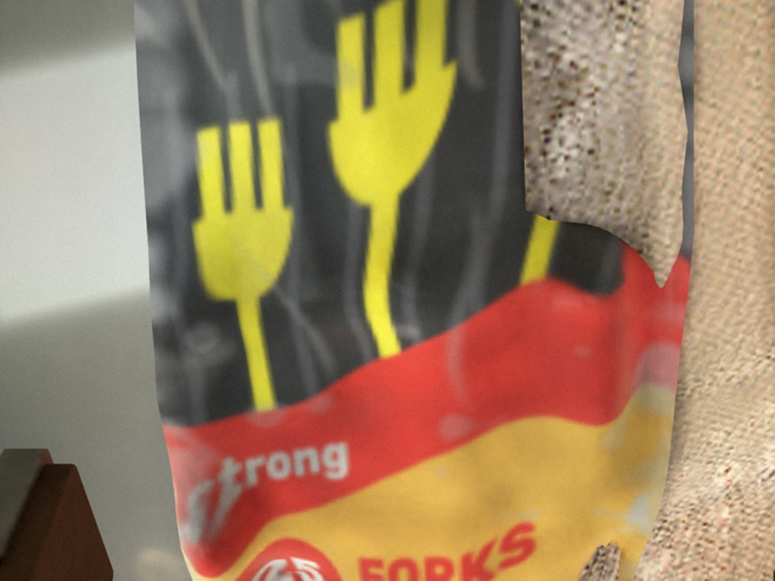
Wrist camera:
Relative to the jaws, the side-to-side position of the point at x=515, y=116 is 1.0 cm right.
The Euclidean distance from the gripper fingertips to the point at x=580, y=506 is 3.7 cm.
To reach the point at x=764, y=316, the hand has to go right.
Counting only the direction the gripper points, the point at x=764, y=316 is ahead of the jaw tips by 2.4 cm.
